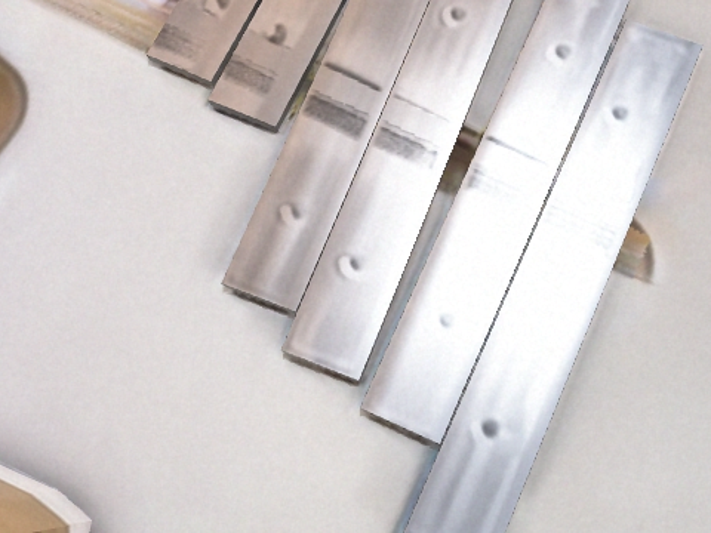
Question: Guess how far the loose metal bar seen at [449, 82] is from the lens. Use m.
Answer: Around 0.361 meters.

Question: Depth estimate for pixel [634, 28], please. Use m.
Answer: Around 0.361 meters.

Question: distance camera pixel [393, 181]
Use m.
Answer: Around 0.351 meters.

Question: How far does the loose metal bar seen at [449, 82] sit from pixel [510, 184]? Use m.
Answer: Around 0.052 meters.

